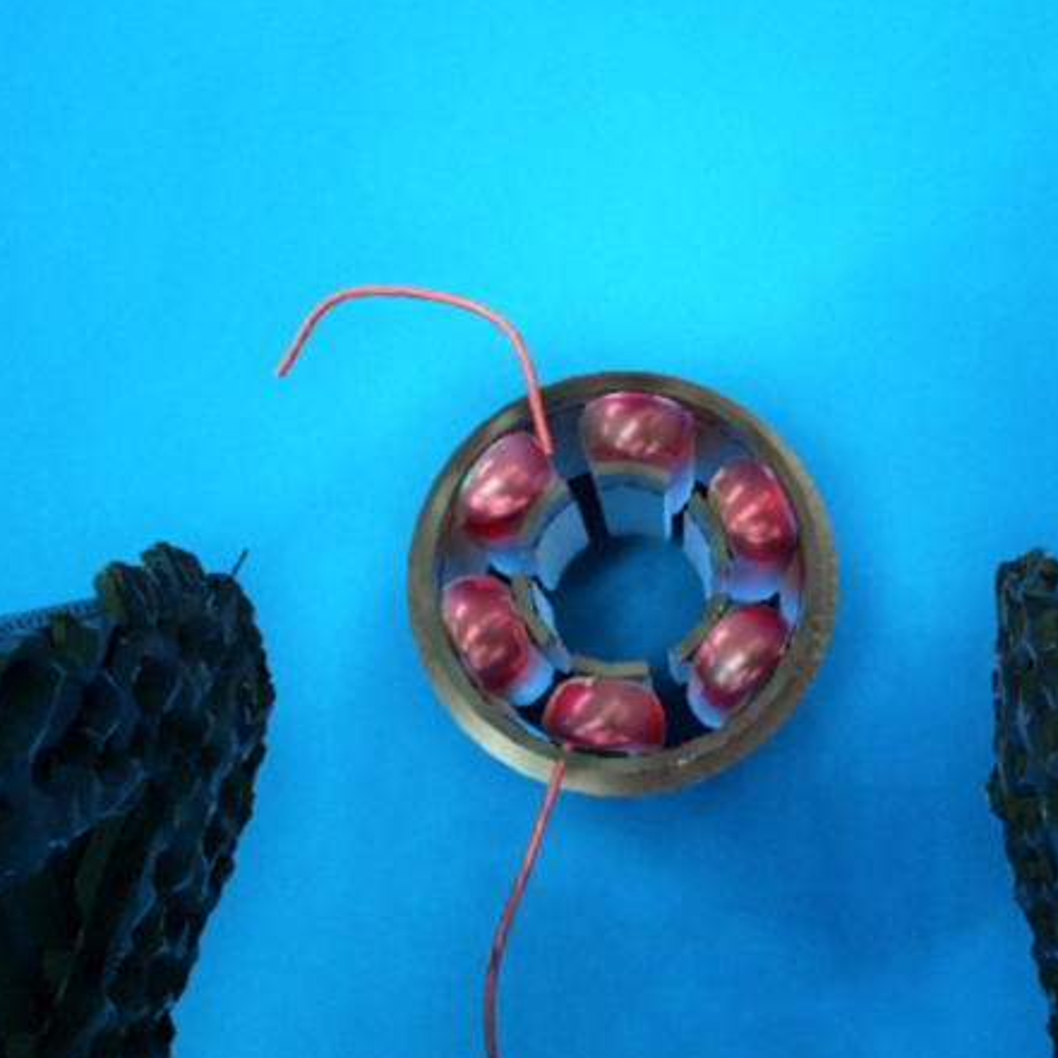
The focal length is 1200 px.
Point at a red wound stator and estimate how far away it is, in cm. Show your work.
Pixel: (514, 476)
Opposite edges: (432, 685), (837, 563)
Size in the image = √((837 - 432)² + (685 - 563)²) = 423 px
Real size ≈ 3.5 cm
Distance from the camera = focal length × real size / size in the image = 1200 × 3.5 / 423 = 9.9 cm
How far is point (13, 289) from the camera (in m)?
0.128
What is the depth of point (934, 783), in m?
0.117
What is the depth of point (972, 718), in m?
0.118
